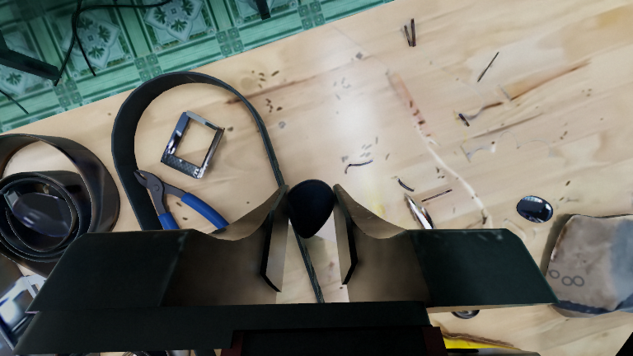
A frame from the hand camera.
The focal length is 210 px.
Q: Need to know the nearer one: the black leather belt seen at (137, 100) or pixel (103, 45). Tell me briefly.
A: The black leather belt seen at (137, 100), I think.
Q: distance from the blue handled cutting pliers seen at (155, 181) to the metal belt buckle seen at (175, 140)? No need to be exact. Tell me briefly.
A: I'd say 0.05 metres.
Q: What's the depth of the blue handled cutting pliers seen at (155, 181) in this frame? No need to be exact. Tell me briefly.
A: The camera is 0.21 metres from the blue handled cutting pliers seen at (155, 181).
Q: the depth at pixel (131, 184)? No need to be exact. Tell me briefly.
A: Looks like 0.20 metres.
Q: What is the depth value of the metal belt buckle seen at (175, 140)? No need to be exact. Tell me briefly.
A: It's about 0.21 metres away.
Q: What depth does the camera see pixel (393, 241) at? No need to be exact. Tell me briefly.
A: It's roughly 0.04 metres from the lens.
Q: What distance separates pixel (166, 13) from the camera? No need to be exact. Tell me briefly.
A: About 0.69 metres from the camera.
